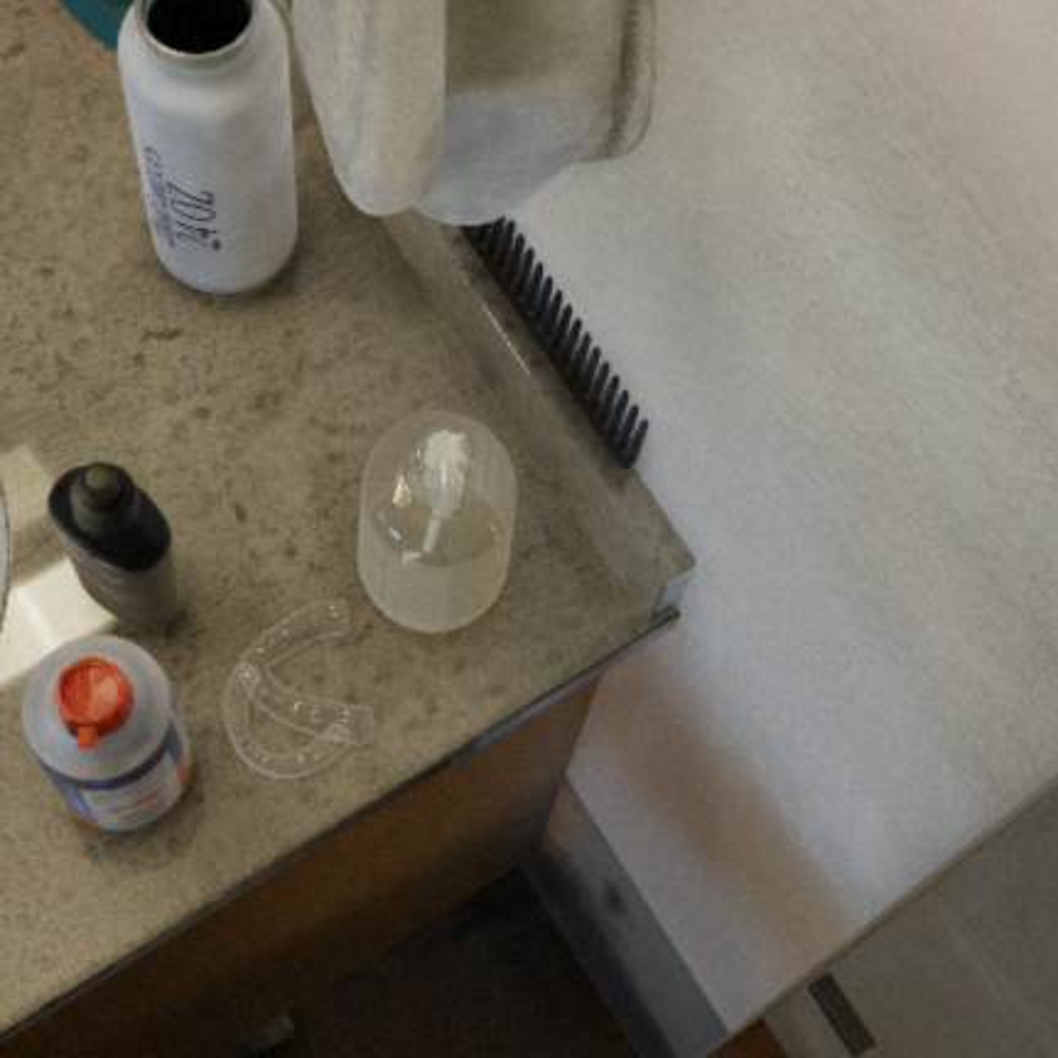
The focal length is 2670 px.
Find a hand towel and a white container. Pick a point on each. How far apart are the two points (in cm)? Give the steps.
Hand towel: at (511, 52), depth ≈ 95.5 cm
White container: at (244, 222), depth ≈ 125.7 cm
Offset in the image plane ≈ 14.4 cm
Depth offset = 125.7 - 95.5 = 30.2 cm
Distance = sqrt(offset in the image plane^2 + depth offset^2) = sqrt(14.4^2 + 30.2^2) = 33.5 cm
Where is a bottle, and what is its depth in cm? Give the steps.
Pixel: (109, 784)
Edges: (41, 765), (176, 698)
Span in pixels = sqrt((176 - 41)^2 + (765 - 698)^2) = 151 px
True span ≈ 6.3 cm
Distance from the camera = focal length * true span / span in pixels = 2670 * 6.3 / 151 = 111.4 cm
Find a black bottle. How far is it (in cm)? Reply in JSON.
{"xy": [143, 560], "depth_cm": 117.6}
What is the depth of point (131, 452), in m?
1.317
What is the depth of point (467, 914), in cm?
214.4
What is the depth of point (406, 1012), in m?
2.115
